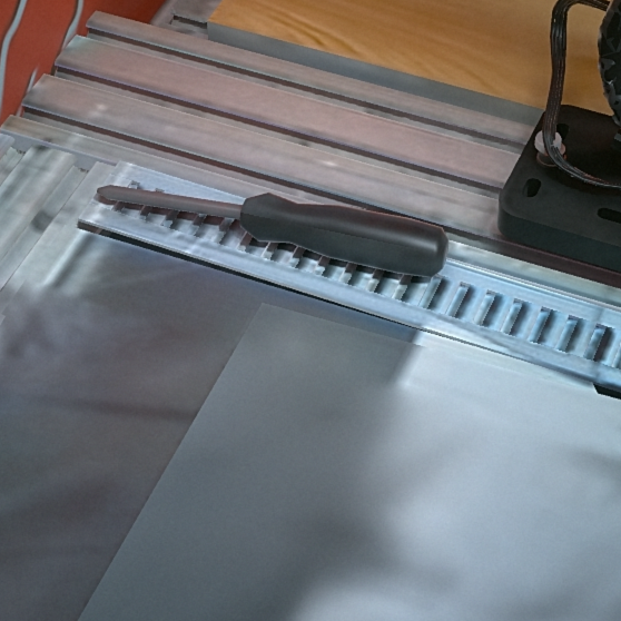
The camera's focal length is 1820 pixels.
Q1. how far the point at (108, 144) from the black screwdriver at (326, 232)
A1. About 11.8 cm apart.

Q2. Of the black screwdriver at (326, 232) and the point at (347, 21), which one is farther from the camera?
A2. The point at (347, 21) sits farther back.

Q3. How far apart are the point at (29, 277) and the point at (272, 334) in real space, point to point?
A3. About 10.3 cm.

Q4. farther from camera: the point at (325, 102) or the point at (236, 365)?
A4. The point at (325, 102) is further away.

